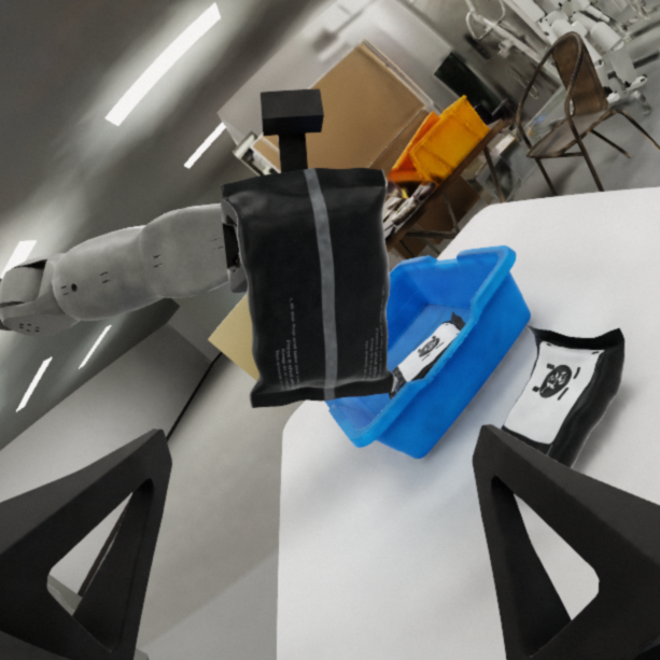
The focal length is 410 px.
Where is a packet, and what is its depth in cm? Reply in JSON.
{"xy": [291, 246], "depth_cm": 18.8}
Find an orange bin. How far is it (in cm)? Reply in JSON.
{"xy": [454, 136], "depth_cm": 128.1}
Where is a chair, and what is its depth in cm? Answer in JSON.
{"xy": [580, 61], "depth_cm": 120.9}
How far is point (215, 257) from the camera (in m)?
0.389
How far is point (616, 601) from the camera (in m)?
0.040
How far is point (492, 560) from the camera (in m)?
0.086
